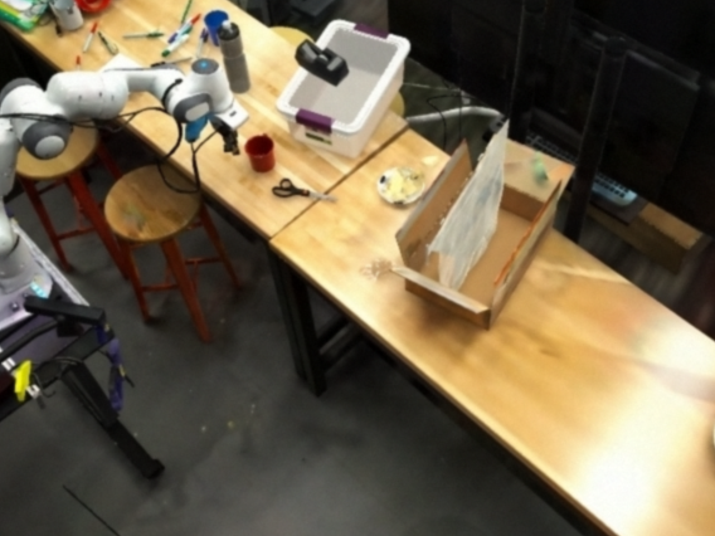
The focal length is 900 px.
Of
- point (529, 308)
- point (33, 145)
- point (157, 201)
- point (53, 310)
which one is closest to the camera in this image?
point (53, 310)

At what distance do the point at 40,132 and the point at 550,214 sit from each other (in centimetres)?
130.7

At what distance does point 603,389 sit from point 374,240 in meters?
0.759

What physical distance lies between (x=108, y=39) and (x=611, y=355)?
1.969 meters

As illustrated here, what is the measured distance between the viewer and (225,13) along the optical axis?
3.006 meters

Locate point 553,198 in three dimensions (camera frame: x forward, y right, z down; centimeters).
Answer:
(237.0, 51.6, -18.4)

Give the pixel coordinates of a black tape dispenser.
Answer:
(311,55)

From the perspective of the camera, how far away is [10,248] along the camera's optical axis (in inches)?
89.45

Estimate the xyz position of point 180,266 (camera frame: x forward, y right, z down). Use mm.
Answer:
(3163, -618, -6)

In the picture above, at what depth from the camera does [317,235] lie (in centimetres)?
260.1

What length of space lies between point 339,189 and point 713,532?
4.520ft

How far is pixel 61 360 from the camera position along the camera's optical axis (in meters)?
2.481

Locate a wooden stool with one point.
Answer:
(86, 150)

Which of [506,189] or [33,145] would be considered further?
[506,189]

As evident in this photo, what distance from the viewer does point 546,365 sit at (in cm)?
232.6

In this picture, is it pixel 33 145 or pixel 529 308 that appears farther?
pixel 529 308

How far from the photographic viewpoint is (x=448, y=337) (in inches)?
94.05

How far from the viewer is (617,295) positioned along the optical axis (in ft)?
7.975

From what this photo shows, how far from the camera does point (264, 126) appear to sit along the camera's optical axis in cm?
284.7
